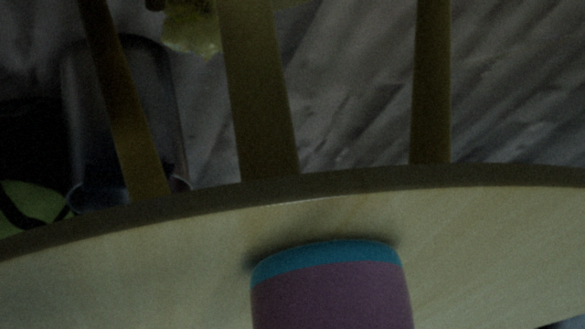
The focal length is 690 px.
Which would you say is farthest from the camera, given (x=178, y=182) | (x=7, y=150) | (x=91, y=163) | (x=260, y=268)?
(x=178, y=182)

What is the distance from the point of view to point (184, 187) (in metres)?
1.40

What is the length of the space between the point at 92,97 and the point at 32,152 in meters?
0.18

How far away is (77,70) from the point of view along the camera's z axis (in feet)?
4.38

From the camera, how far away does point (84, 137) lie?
4.166 ft

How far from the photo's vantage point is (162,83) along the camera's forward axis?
4.444 ft

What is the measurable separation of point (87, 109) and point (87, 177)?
0.15 meters

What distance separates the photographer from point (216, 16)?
824 mm

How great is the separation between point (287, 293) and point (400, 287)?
0.06m

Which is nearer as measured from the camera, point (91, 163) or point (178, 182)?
point (91, 163)

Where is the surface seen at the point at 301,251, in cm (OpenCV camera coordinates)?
(0.4, 4.1, 32.5)

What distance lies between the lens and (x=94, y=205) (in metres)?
1.41

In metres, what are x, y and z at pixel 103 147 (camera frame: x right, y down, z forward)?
(-0.342, -0.031, 1.245)

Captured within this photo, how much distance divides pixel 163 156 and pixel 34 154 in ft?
0.92

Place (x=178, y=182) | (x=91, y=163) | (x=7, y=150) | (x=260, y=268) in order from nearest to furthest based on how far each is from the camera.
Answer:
(x=260, y=268) → (x=91, y=163) → (x=7, y=150) → (x=178, y=182)

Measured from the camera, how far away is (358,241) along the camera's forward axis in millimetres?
329

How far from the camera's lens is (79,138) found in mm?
1277

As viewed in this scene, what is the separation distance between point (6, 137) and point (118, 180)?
0.883 feet

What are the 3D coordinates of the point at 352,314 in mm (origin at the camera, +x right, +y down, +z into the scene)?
(27, 68, 310)

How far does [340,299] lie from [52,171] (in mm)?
1157

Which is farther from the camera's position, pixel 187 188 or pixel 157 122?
pixel 187 188

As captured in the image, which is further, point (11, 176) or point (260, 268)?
point (11, 176)

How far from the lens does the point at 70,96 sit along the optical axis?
4.363 ft
